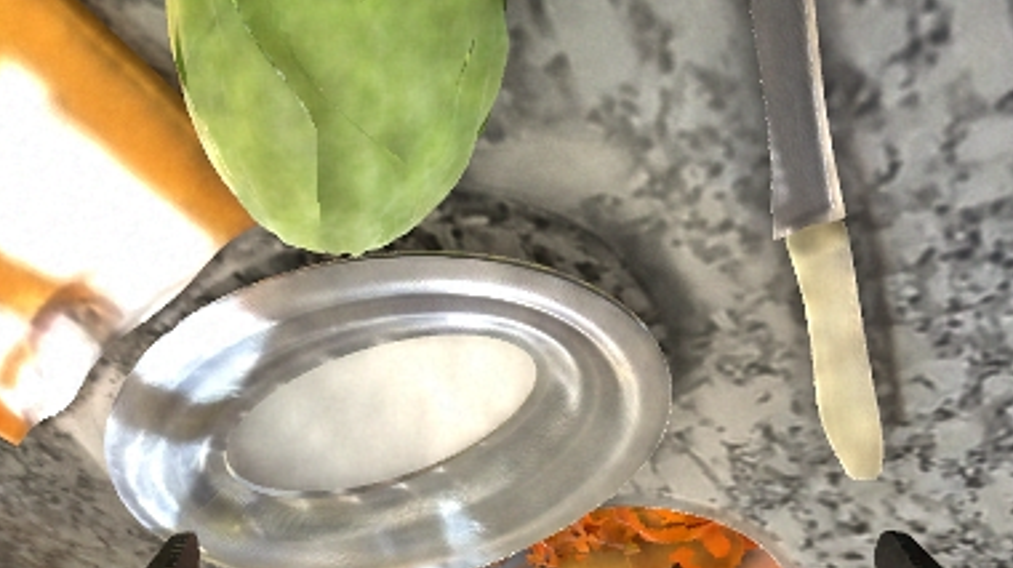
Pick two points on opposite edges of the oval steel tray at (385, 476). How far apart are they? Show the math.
Actual span ≈ 18.9 cm
Edges: (109, 418), (669, 418)
Span in the image = 669 − 109 = 560 px
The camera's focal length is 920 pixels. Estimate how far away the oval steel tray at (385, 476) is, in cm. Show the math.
Depth = focal length × actual span / span in the image = 920 × 18.9 / 560 = 31.1 cm
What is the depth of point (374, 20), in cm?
16.1
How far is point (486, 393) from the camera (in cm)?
30.1
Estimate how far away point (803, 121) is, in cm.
21.7
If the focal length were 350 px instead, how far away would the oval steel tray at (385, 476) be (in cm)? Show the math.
Depth = focal length × actual span / span in the image = 350 × 18.9 / 560 = 11.8 cm
